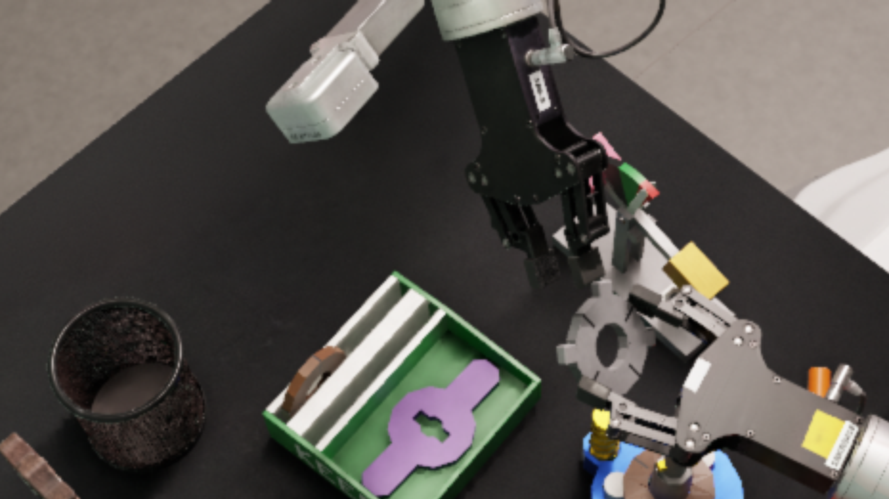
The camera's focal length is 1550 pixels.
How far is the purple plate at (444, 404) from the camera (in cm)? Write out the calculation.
Actual size ≈ 6.0 cm
Opposite edges: (412, 392), (450, 466)
Size in the image = √((450 - 412)² + (466 - 392)²) = 83 px
Depth = focal length · actual size / size in the image = 1550 · 6.0 / 83 = 112.0 cm
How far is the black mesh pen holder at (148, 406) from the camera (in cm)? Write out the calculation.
Actual size ≈ 12.6 cm
Opposite edges: (88, 305), (169, 466)
Size in the image = √((169 - 88)² + (466 - 305)²) = 180 px
Depth = focal length · actual size / size in the image = 1550 · 12.6 / 180 = 108.5 cm
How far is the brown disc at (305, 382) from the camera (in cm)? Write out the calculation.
Actual size ≈ 5.6 cm
Opposite edges: (281, 409), (337, 348)
Size in the image = √((337 - 281)² + (409 - 348)²) = 83 px
Depth = focal length · actual size / size in the image = 1550 · 5.6 / 83 = 104.6 cm
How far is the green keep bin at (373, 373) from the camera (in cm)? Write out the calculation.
Actual size ≈ 14.5 cm
Opposite edges: (333, 485), (471, 325)
Size in the image = √((471 - 333)² + (485 - 325)²) = 211 px
Depth = focal length · actual size / size in the image = 1550 · 14.5 / 211 = 106.5 cm
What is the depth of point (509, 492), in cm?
105.3
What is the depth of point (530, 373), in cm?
105.7
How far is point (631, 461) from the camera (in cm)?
100.9
